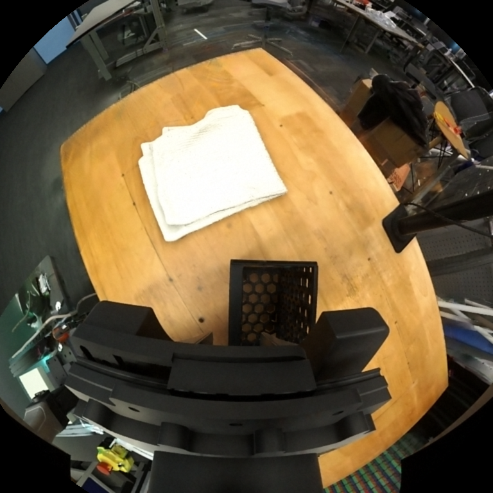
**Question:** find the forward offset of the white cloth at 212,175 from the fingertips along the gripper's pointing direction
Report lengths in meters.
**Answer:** 0.22 meters.

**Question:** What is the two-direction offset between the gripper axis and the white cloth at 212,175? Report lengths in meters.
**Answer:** It's 0.04 meters left and 0.10 meters up.

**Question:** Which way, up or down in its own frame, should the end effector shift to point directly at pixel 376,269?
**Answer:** Move the gripper down.

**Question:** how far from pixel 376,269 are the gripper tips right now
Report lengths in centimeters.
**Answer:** That's about 30 centimeters.

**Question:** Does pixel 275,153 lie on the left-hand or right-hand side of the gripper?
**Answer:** Right for pixel 275,153.

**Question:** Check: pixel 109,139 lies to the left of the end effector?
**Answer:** yep

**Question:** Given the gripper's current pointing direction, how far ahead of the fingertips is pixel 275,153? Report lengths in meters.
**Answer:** Approximately 0.26 meters.

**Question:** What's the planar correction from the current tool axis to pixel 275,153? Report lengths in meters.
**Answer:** Shift 0.06 meters right and 0.14 meters up.

